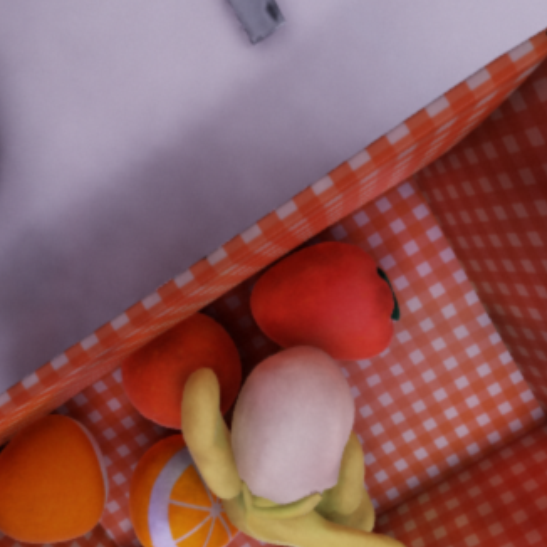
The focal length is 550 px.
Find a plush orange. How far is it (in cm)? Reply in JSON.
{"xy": [66, 492], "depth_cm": 21.3}
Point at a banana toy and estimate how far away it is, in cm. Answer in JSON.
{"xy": [292, 406], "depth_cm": 17.4}
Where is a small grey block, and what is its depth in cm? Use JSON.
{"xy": [260, 14], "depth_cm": 21.1}
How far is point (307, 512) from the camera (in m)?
0.20
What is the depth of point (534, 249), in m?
0.18
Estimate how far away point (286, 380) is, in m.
0.17
